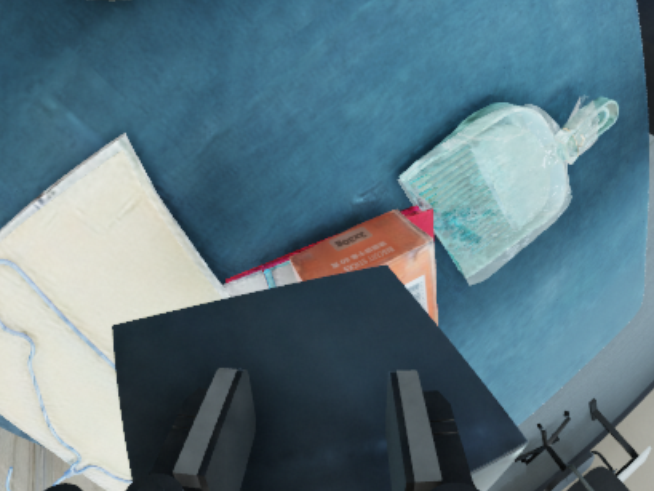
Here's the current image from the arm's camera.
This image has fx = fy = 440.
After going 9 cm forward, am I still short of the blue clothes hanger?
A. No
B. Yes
B
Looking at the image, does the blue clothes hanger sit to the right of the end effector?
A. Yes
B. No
B
